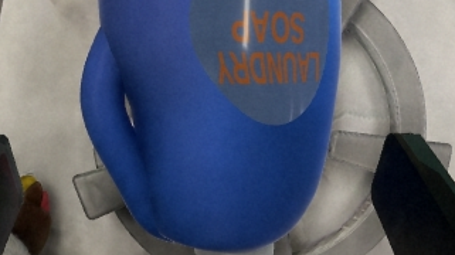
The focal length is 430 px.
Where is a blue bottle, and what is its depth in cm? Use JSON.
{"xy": [197, 80], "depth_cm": 9.9}
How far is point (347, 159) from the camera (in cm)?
13.6
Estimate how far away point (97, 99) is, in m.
0.106
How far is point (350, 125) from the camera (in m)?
0.157
